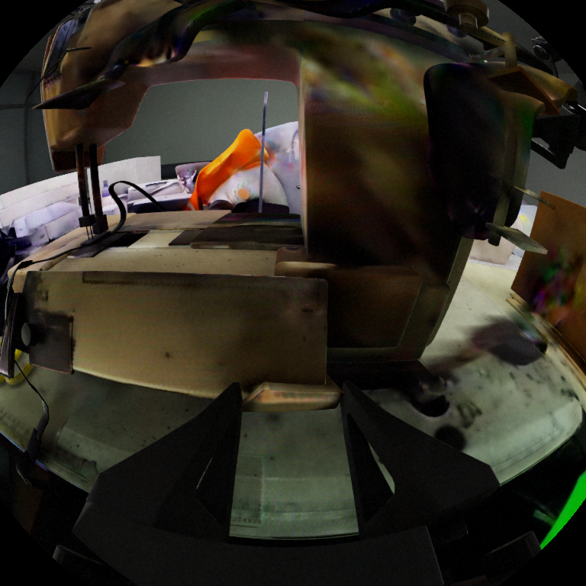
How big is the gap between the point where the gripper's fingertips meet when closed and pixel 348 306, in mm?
79

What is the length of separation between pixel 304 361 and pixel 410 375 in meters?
0.162

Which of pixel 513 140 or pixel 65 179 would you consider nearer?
pixel 513 140

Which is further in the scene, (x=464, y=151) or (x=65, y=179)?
(x=65, y=179)

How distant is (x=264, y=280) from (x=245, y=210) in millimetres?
486

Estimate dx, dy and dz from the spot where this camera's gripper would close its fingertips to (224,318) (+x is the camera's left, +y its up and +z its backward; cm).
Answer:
(3.2, 3.3, -0.9)

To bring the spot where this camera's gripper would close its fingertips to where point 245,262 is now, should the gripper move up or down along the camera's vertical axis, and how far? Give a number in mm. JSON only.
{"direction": "up", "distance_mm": 69}

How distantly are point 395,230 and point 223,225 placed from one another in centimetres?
17.4

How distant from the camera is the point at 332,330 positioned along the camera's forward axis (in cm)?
17.6

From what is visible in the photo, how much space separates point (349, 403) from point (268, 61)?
8.96 inches

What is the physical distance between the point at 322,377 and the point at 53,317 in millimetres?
176

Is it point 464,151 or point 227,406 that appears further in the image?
point 464,151

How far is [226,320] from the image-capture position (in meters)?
0.116

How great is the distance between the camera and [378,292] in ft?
0.527

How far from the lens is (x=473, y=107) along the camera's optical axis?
0.083m

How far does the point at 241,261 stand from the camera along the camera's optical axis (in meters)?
0.186

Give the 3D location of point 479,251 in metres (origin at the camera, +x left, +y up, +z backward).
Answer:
(-0.611, 0.136, -0.639)

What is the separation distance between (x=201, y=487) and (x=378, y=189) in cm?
18.8

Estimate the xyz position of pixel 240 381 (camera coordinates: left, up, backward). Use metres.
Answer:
(0.025, -0.043, -0.113)

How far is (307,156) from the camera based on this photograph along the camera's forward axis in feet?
0.452

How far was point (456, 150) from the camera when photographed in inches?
4.42

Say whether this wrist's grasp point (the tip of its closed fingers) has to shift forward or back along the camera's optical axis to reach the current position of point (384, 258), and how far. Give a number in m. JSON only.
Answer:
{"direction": "forward", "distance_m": 0.065}

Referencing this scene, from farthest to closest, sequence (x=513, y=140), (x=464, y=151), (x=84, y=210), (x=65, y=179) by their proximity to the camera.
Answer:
1. (x=65, y=179)
2. (x=84, y=210)
3. (x=464, y=151)
4. (x=513, y=140)

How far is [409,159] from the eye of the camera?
0.444 feet

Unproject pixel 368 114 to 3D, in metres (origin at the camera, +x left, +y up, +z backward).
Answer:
(-0.047, 0.112, -0.122)

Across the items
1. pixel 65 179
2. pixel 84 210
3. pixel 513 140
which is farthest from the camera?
pixel 65 179

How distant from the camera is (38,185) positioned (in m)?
0.343
